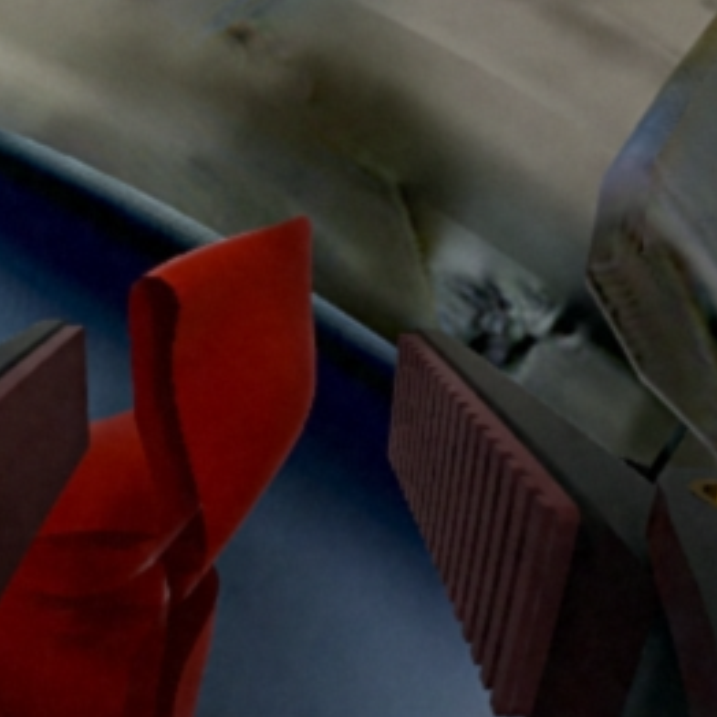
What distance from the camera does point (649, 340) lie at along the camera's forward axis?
28.3 centimetres

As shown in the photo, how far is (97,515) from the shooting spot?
0.445 ft

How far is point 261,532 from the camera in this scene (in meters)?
0.221

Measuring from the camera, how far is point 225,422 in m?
0.104

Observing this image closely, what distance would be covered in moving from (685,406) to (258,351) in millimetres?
224

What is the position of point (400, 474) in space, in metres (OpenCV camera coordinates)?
(0.007, 0.018, 0.118)

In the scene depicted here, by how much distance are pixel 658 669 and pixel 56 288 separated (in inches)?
9.15

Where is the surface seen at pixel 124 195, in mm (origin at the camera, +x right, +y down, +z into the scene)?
(-81, -60, 261)

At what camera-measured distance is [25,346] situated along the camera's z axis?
0.320ft

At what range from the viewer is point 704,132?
0.304m

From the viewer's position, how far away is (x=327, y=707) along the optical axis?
212 millimetres

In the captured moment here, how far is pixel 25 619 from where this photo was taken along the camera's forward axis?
0.364 feet

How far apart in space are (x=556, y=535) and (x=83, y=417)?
84mm

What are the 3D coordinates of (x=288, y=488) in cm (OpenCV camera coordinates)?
(-2.1, 3.9, 22.6)

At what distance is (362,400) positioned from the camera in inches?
9.36

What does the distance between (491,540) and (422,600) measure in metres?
0.163
